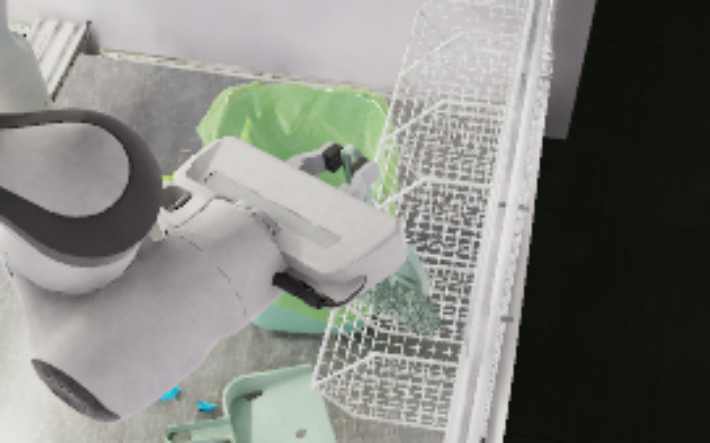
**Question:** Pixel (577, 365) is how far from the green dustpan seen at (289, 407)? A rough figure will do.
**Answer:** 3 feet

**Question:** What depth does the camera see the green dustpan seen at (289, 407) at? A rough figure will do.
**Answer:** 5 feet

**Question:** Pixel (554, 289) or pixel (268, 397): which one is farther away from the camera?
**Answer:** pixel (554, 289)

**Question:** So is pixel (577, 365) further from the camera than 20 feet, would you say? (Y/N)
**Answer:** N

**Question:** How far are pixel (61, 339) and pixel (268, 397) from each other? A rough figure will do.
**Answer:** 2 feet

**Question:** Give me the range from the camera to pixel (415, 213). A rough figure will do.
**Answer:** 5 feet

